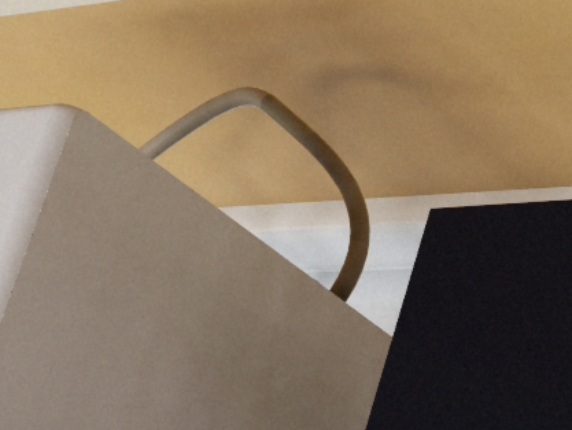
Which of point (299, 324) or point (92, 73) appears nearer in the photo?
point (299, 324)

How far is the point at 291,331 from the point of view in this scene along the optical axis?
3.605ft

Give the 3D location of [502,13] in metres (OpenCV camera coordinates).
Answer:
(0.096, -0.089, 1.156)

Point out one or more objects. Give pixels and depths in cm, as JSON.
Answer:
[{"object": "hose", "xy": [362, 227], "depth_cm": 117.2}]

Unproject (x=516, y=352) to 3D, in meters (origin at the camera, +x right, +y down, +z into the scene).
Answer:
(0.080, 0.047, 0.902)

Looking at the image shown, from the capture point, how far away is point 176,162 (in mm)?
1424

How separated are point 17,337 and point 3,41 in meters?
0.39

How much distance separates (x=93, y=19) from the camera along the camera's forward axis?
1.29 metres

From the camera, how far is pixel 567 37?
1.16m

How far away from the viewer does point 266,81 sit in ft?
4.25

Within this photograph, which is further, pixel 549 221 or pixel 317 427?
pixel 317 427

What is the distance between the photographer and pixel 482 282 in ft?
3.04

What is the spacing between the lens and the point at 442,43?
3.938 feet

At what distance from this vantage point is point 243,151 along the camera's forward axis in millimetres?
1383

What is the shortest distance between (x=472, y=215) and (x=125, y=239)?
15.5 cm

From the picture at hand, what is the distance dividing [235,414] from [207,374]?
23mm

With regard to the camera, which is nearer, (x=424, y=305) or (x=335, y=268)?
(x=424, y=305)

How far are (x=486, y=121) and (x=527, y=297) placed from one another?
359mm
